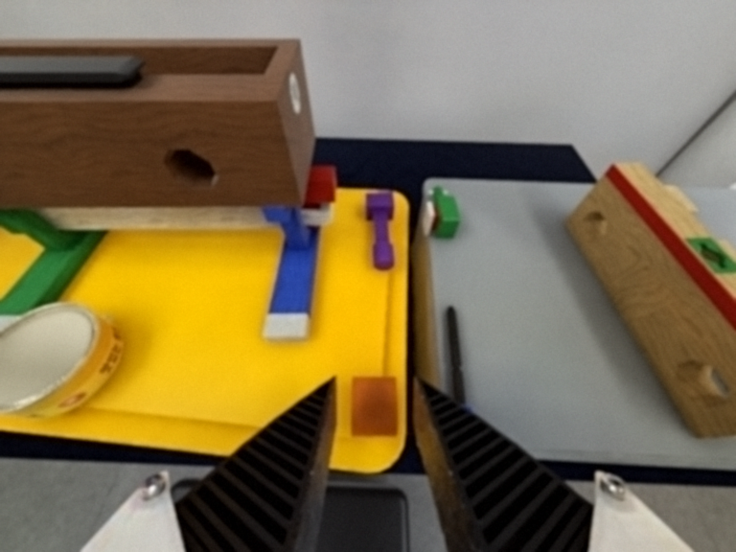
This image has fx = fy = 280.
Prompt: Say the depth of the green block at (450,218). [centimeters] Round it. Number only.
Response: 26

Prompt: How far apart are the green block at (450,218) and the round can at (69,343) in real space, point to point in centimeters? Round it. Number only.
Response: 31

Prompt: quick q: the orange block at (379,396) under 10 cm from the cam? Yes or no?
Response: no

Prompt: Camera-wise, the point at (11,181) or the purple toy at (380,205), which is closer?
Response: point at (11,181)

